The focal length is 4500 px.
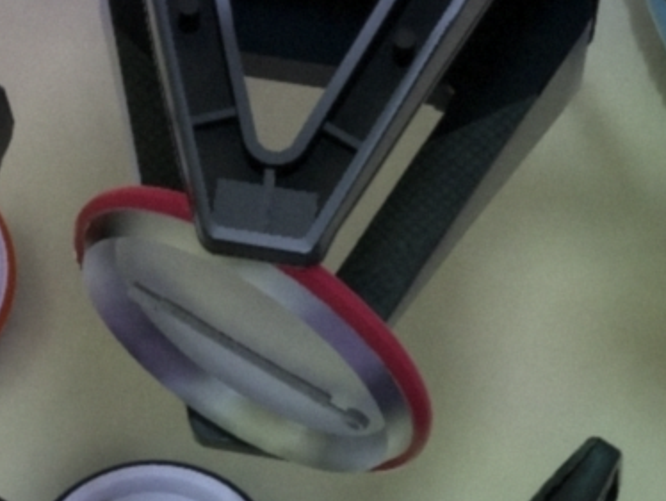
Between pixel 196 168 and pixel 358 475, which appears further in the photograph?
pixel 358 475

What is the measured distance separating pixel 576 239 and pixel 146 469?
0.089 metres

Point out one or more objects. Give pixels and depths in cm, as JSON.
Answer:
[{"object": "round brooch", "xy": [317, 409], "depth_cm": 55.4}]

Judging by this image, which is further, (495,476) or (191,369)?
(495,476)

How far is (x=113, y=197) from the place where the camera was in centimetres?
53.4

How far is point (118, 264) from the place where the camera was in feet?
1.811

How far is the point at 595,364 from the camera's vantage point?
2.554 ft

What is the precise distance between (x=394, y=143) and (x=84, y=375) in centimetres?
25.5

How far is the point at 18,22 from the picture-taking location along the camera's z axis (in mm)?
811

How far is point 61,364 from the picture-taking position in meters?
0.778

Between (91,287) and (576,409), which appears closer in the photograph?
(91,287)

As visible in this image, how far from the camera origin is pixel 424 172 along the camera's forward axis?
0.584 meters

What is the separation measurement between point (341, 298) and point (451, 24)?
3.5 centimetres

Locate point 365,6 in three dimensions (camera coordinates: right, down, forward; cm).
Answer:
(0.4, -3.2, 59.8)

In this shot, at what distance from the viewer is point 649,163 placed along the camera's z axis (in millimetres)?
798

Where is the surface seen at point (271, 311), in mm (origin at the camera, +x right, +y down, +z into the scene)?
(-7, 7, 536)

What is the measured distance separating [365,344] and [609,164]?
10.87 inches

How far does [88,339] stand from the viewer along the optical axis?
78.0 cm
